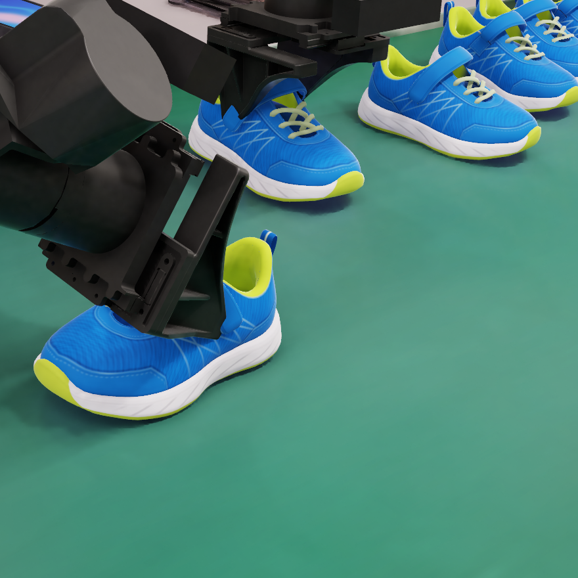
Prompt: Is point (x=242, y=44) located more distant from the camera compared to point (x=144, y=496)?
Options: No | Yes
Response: Yes

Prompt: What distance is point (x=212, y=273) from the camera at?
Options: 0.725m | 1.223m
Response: 0.725m

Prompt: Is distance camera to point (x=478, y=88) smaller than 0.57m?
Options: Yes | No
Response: No

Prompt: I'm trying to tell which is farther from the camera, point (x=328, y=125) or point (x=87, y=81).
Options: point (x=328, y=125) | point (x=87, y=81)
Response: point (x=328, y=125)

